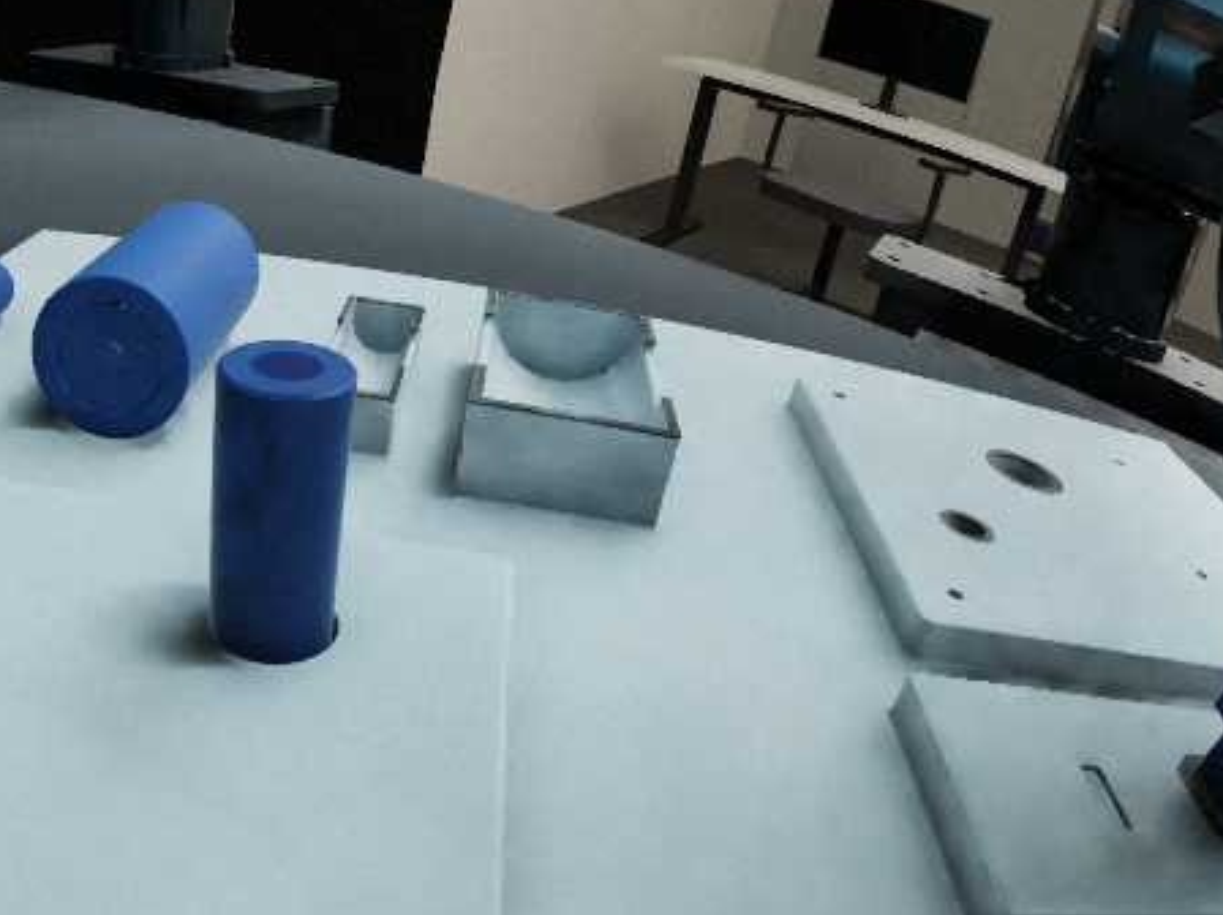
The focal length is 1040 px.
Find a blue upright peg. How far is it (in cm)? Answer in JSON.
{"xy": [260, 477], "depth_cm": 10.8}
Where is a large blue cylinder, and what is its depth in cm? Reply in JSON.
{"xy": [88, 358], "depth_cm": 17.5}
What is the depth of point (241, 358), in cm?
10.9
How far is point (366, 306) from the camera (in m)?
0.234
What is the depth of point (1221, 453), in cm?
37.3
